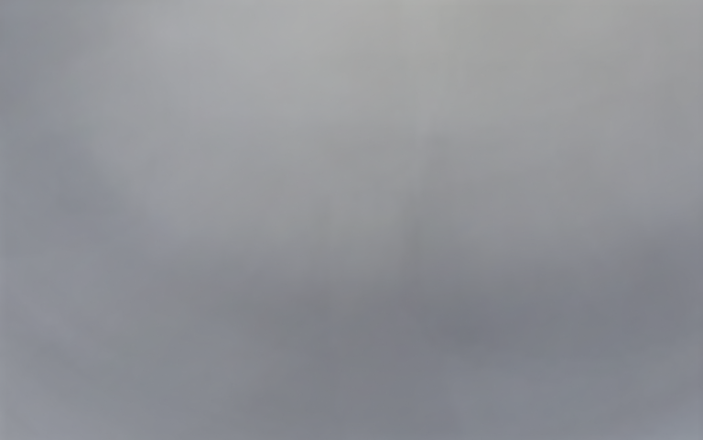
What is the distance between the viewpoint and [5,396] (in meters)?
0.022

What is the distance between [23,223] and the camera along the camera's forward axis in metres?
0.025

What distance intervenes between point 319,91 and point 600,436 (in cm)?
1.4

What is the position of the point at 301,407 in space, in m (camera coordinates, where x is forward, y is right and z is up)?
(0.022, -0.001, -0.005)

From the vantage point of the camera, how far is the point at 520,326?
0.023 m

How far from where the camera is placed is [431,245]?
0.024m

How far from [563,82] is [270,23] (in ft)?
0.034

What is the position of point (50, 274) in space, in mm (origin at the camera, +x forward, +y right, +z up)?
(24, -9, -2)

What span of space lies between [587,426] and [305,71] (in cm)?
1.4

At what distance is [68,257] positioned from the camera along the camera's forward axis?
0.080 feet

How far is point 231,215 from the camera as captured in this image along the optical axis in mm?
24

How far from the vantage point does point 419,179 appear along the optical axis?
25mm

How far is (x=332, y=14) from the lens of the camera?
0.027 metres

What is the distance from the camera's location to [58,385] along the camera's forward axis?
23mm

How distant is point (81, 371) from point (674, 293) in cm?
1.8

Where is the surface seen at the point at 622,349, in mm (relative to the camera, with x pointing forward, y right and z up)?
(23, 8, -4)
